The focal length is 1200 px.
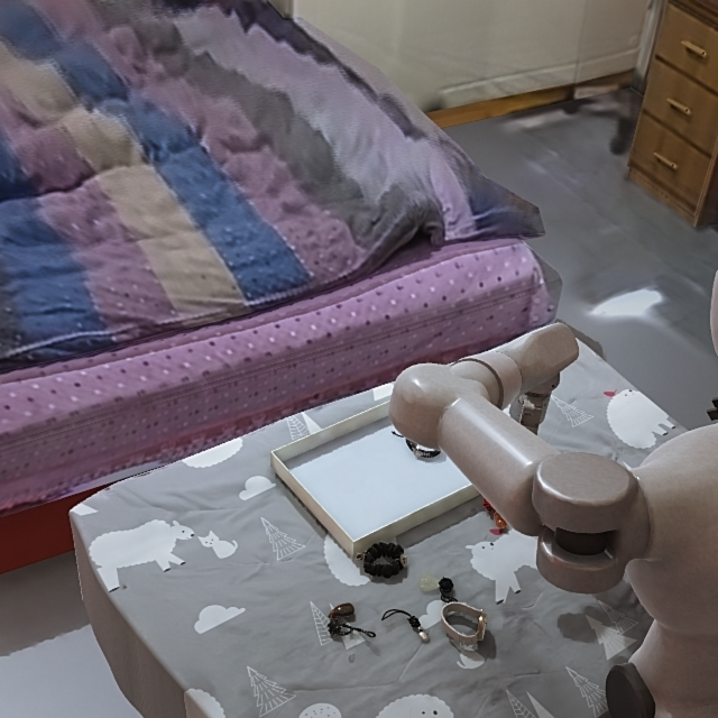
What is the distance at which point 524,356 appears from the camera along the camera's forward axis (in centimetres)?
167.1

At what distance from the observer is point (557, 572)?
129.0 centimetres

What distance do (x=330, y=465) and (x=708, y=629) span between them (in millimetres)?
790

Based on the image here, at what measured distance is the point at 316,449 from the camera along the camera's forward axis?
206.4cm

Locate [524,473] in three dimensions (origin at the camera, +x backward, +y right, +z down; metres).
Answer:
(-1.329, 0.184, 0.128)

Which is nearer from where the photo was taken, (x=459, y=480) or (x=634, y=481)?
(x=634, y=481)

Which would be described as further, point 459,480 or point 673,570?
point 459,480

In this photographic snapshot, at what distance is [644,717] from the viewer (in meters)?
1.546

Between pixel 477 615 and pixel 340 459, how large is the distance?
0.392 metres

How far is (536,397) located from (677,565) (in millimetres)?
551

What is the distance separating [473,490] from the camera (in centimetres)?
199.3

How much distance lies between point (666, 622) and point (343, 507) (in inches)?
26.49

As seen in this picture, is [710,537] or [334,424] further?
[334,424]

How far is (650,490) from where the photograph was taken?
1282 millimetres

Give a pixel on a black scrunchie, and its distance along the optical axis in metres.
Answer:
(394, 550), 1.878 metres

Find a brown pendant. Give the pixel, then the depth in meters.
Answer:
(336,628), 1.757 meters

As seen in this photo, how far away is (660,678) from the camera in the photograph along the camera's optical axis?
5.026 ft

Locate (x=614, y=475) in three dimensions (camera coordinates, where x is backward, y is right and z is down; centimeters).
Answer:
(-128.9, 27.4, 12.5)

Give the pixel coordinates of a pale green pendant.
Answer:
(430, 585)

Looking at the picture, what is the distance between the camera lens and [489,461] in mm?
1376
